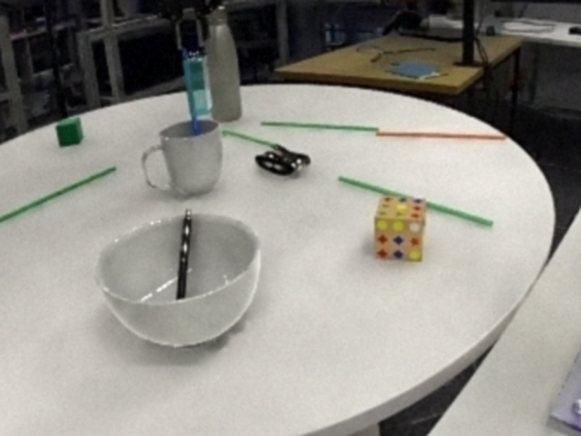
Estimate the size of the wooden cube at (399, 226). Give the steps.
Actual span ≈ 7.3 cm
Edge pixels: (399, 196), (399, 259)
Span in pixels = 259 - 196 = 63 px
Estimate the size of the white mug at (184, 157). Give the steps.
Actual span ≈ 12.1 cm
Edge pixels: (141, 157), (223, 157)
Span in pixels = 223 - 141 = 82 px
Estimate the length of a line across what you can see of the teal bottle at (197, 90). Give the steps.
Actual span ≈ 8.5 cm
Edge pixels: (193, 53), (201, 115)
Span in pixels = sqrt((201 - 193)^2 + (115 - 53)^2) = 63 px
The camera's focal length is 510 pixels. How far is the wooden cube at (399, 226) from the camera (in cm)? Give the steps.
Distance = focal length * actual span / span in pixels = 510 * 7.3 / 63 = 59.1 cm
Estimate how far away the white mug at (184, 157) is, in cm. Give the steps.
Distance = focal length * actual span / span in pixels = 510 * 12.1 / 82 = 75.3 cm
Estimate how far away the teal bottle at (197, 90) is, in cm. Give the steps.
Distance = focal length * actual span / span in pixels = 510 * 8.5 / 63 = 68.8 cm
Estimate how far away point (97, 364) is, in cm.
41.8
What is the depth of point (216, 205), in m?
0.710
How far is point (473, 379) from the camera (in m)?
0.398
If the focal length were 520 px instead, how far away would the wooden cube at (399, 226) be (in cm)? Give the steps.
Distance = focal length * actual span / span in pixels = 520 * 7.3 / 63 = 60.3 cm
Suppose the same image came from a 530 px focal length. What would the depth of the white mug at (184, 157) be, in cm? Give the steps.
Distance = focal length * actual span / span in pixels = 530 * 12.1 / 82 = 78.2 cm
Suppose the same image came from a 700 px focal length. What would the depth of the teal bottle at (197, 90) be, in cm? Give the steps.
Distance = focal length * actual span / span in pixels = 700 * 8.5 / 63 = 94.4 cm
